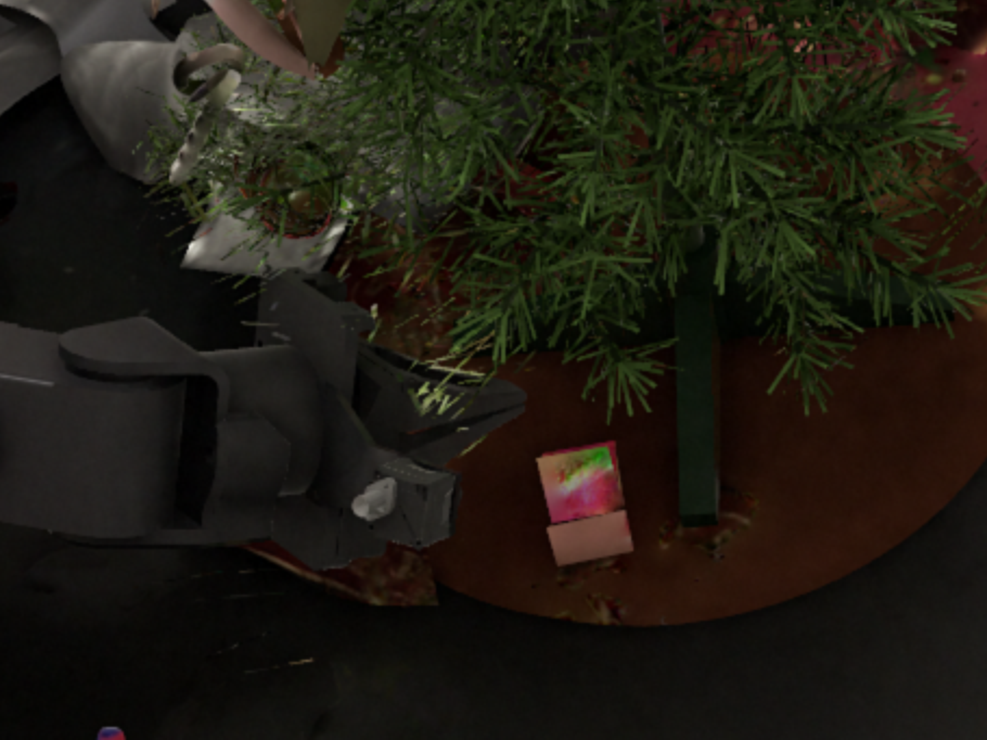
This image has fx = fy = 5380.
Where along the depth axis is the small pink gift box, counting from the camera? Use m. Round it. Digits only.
2.1
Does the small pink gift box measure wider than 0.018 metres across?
Yes.
